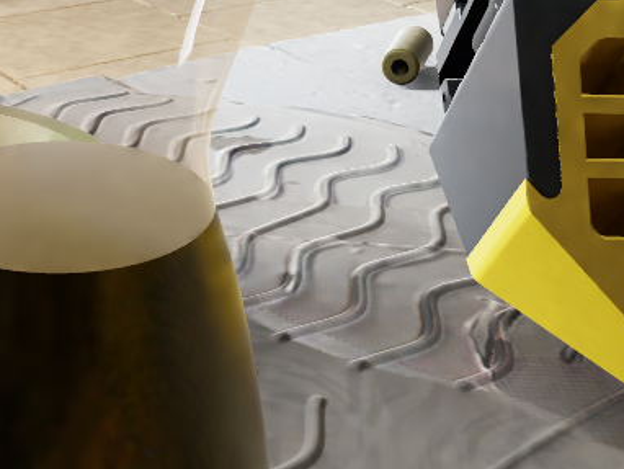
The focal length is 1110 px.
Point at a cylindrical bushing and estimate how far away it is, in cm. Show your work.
Location: (415, 49)
Endpoints: (390, 45), (424, 65)
Span in pixels = √((424 − 390)² + (65 − 45)²) = 39 px
Physical span ≈ 1.5 cm
Distance from the camera = focal length × physical span ÷ span in pixels = 1110 × 1.5 ÷ 39 = 42.7 cm
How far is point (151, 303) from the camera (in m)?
0.12
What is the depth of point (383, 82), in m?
0.44
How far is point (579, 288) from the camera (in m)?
0.18
